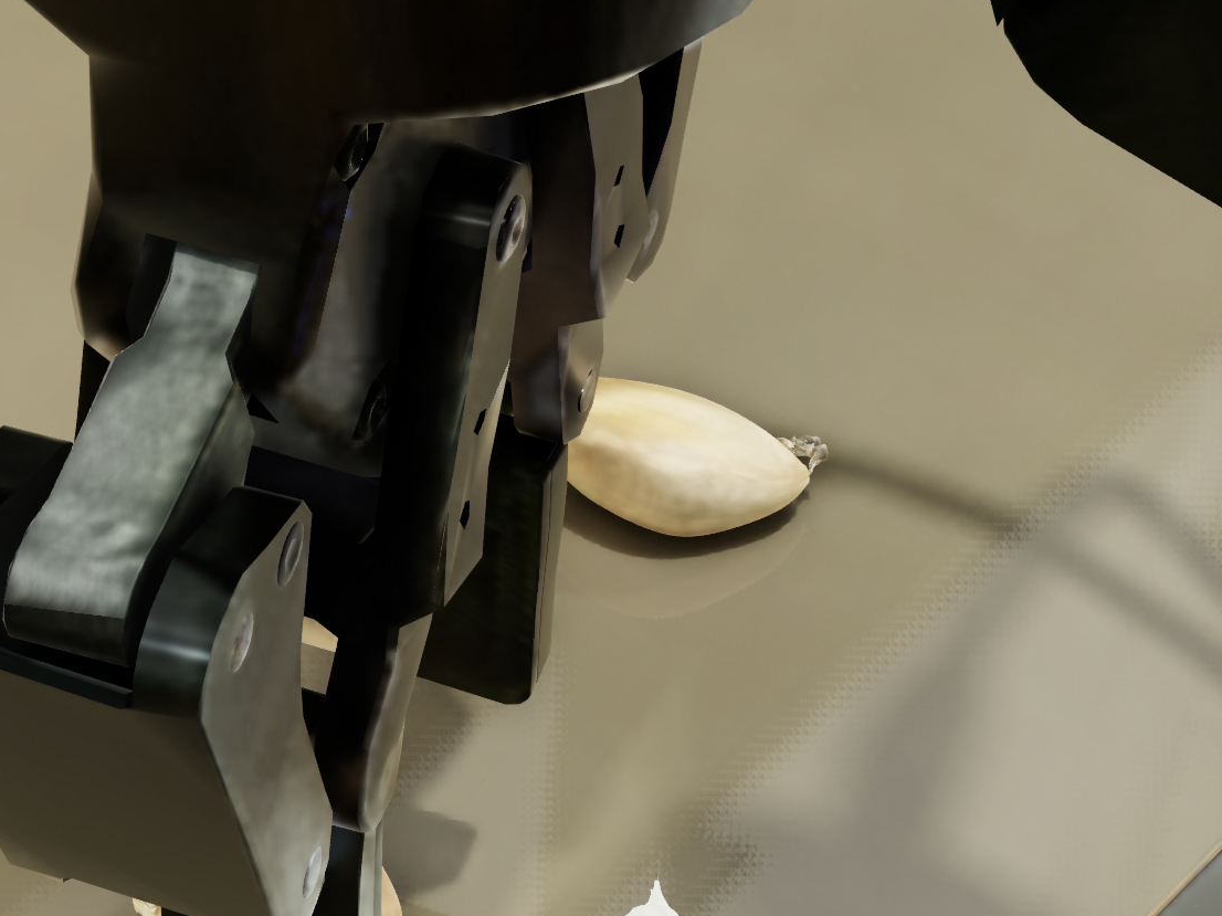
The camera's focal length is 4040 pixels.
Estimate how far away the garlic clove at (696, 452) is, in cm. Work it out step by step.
Actual size ~ 1.7 cm
Edge pixels: (668, 534), (714, 402)
Size in pixels = sqrt((714 - 668)**2 + (534 - 402)**2) = 140 px
Depth = focal length * actual size / size in pixels = 4040 * 1.7 / 140 = 49.1 cm
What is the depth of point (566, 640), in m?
0.477
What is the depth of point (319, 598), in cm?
35.8
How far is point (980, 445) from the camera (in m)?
0.503
